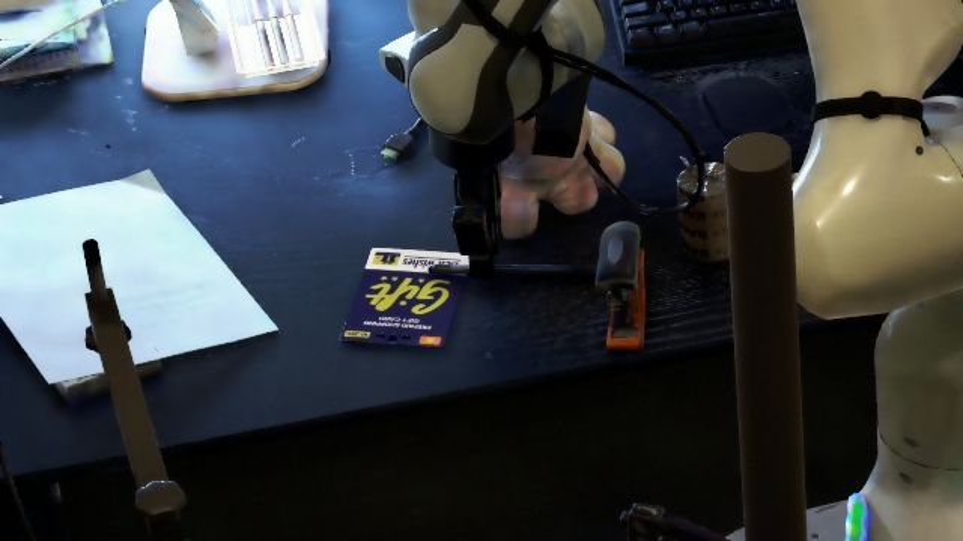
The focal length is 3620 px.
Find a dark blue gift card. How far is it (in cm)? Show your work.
Position in the image: (417, 314)
Opposite edges: (356, 294), (458, 301)
Size in the image = √((458 - 356)² + (301 - 294)²) = 102 px
Actual size ≈ 9.1 cm
Depth = focal length · actual size / size in the image = 3620 · 9.1 / 102 = 323.0 cm
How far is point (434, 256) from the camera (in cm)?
322.6
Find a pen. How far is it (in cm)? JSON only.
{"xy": [509, 271], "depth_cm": 319.2}
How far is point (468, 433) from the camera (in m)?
4.16
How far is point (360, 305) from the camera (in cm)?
317.8
